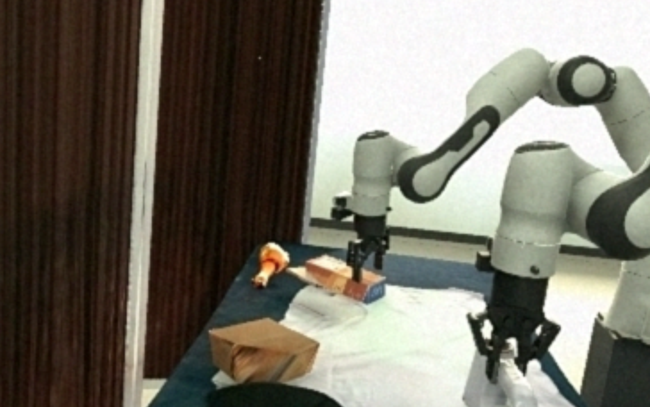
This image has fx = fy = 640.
Input: Would you say the rubber chicken at (274,257) is behind the brown box at (288,354), depth-wise, from the camera's view? (Y/N)
Output: Y
Input: Compare the depth of point (250,347) and point (302,277); which is closer to the camera?
Output: point (250,347)
Input: Quick check: how far is the rubber chicken at (274,257) from point (488,397)?
Output: 77.5 centimetres
Input: What is the depth value of point (302,325)?
Output: 128.8 centimetres
